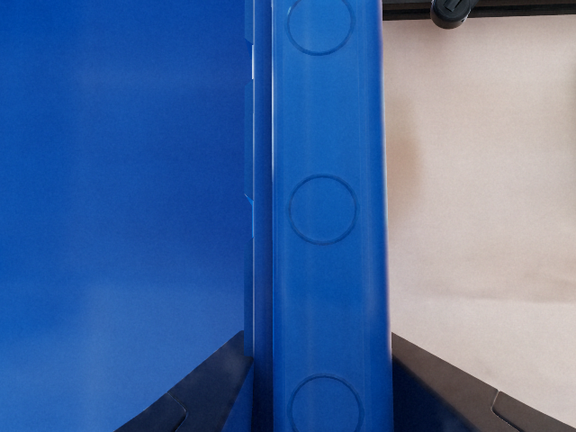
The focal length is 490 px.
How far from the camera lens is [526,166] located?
11.40 inches

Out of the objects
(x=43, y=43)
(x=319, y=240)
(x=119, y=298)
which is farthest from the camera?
(x=43, y=43)

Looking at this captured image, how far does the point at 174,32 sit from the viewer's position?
298 mm

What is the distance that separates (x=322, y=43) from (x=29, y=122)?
28.0 centimetres

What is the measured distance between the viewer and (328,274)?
75 mm

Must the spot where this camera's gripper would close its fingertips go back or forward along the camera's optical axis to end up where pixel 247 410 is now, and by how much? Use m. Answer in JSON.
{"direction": "back", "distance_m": 0.026}

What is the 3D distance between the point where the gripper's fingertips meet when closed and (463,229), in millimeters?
206

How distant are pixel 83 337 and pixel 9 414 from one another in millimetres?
63

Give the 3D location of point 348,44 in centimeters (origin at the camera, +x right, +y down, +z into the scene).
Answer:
(1.0, -2.7, 7.9)

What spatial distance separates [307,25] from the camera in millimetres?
80

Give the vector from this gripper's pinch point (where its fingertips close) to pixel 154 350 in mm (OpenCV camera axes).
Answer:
(-81, 47, 171)

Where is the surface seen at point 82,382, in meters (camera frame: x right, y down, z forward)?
(-0.119, 0.097, 0.282)

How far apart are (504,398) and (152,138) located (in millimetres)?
258

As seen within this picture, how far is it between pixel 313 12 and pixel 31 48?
29.1cm

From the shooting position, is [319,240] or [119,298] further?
[119,298]

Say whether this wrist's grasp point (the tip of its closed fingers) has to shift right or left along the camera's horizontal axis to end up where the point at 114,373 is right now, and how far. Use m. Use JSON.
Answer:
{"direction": "left", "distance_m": 0.104}

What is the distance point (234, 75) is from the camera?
0.29 metres

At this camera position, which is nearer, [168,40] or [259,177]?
[259,177]

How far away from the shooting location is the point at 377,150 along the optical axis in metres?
0.08

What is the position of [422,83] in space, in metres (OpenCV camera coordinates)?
(0.082, -0.081, 0.303)

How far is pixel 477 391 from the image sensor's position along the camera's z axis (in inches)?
2.92

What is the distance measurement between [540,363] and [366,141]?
252 millimetres

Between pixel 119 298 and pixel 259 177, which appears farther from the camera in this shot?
pixel 119 298

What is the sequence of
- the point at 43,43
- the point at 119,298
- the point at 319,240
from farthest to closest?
the point at 43,43 → the point at 119,298 → the point at 319,240

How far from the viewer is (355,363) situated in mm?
73

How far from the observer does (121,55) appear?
300 millimetres

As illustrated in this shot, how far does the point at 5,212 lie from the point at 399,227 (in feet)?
0.79
